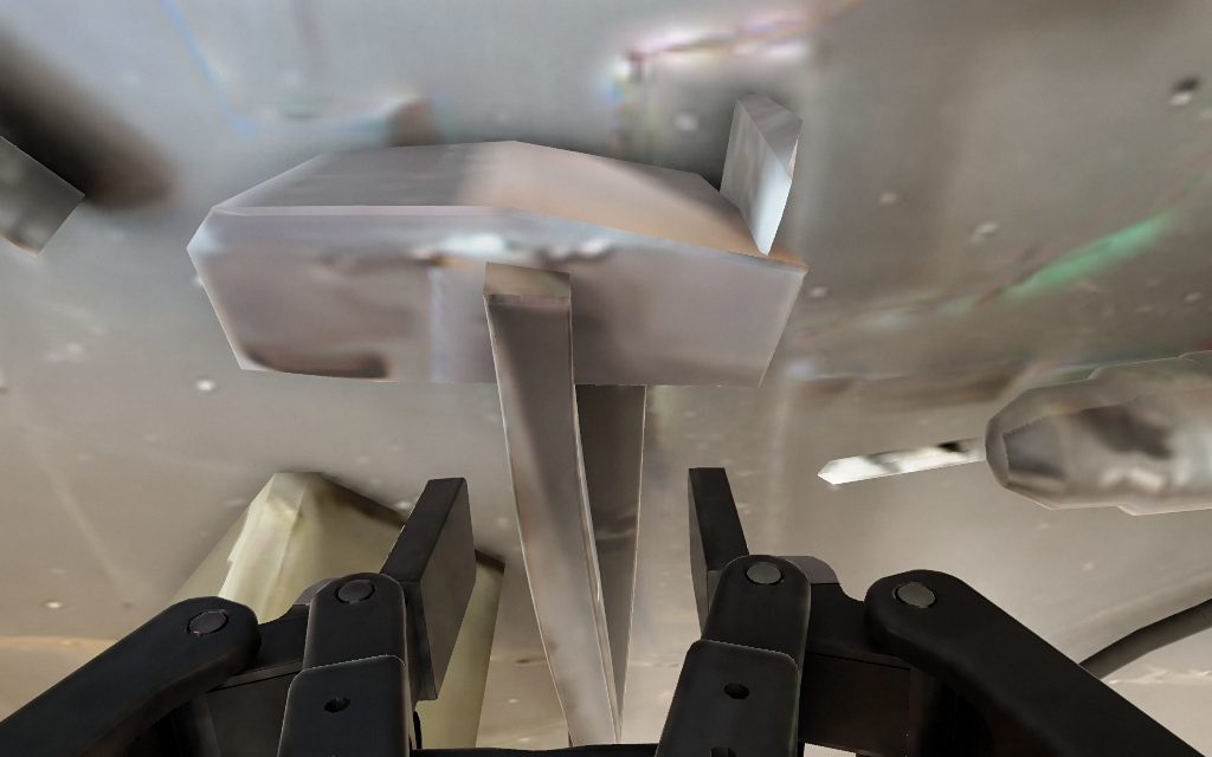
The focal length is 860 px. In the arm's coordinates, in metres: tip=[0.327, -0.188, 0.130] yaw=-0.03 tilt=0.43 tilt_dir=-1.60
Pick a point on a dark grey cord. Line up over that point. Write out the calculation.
Dark grey cord: at (1111, 661)
Where the gripper would land: (584, 382)
Error right in the image ≈ 0.157 m
Error up in the image ≈ -0.125 m
Image right, in the arm's axes = (cos(yaw), sin(yaw)) = (cos(-0.03), sin(-0.03)) = (1.000, -0.030)
Image up, in the arm's axes = (-sin(yaw), cos(yaw)) = (0.030, 1.000)
Move = error right × image right + error up × image up = 0.157 × (1.000, -0.030) + (-0.125) × (0.030, 1.000) = (0.153, -0.130) m
Target = tip + move = (0.327, -0.188) + (0.153, -0.130) = (0.480, -0.318) m
Distance to move = √(0.153² + (-0.130)²) = 0.201 m
Already lined up (within 0.02 m)? 0.201 ≥ 0.02, so no
